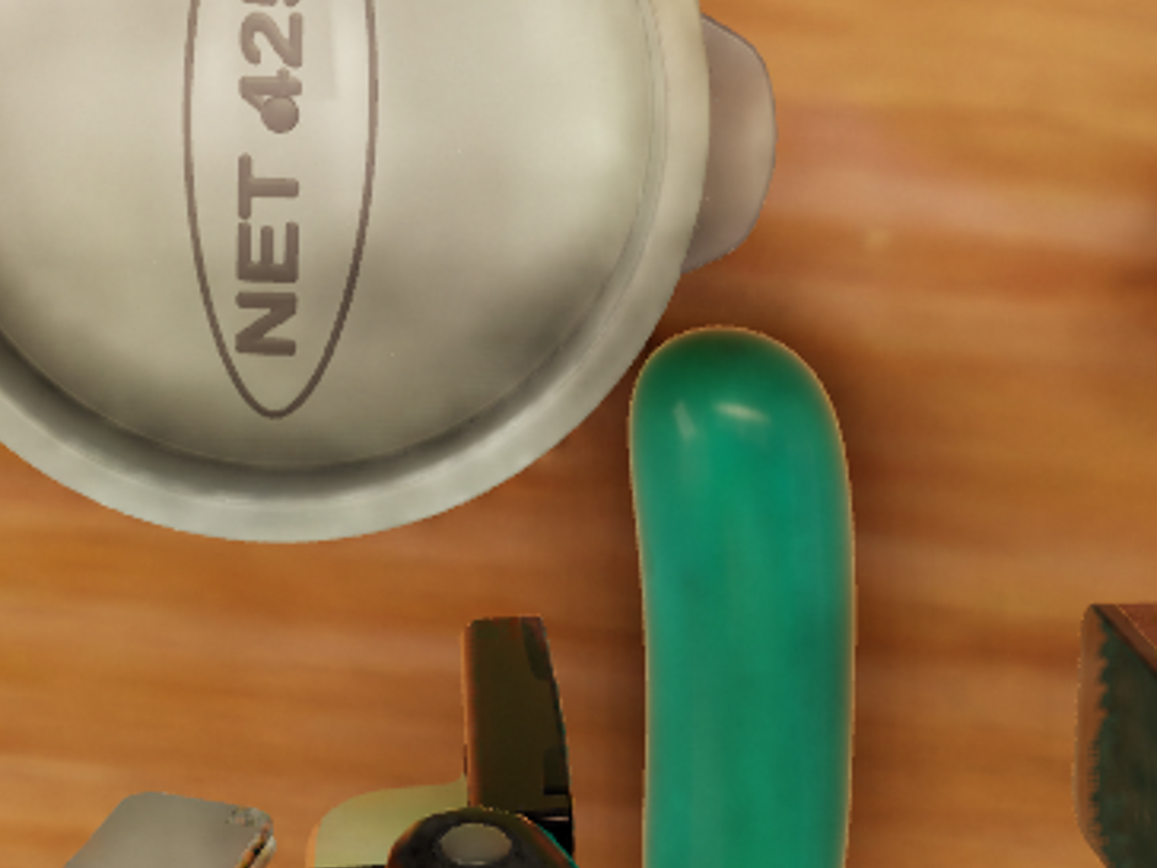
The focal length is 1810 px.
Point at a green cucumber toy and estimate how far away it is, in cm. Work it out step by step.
Location: (739, 748)
Edges: (645, 665), (854, 658)
Span in the image = √((854 - 645)² + (665 - 658)²) = 209 px
Real span ≈ 2.1 cm
Depth = focal length × real span / span in the image = 1810 × 2.1 / 209 = 18.2 cm
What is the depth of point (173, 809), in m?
0.116
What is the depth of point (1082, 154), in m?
0.190
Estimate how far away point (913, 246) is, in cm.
19.3
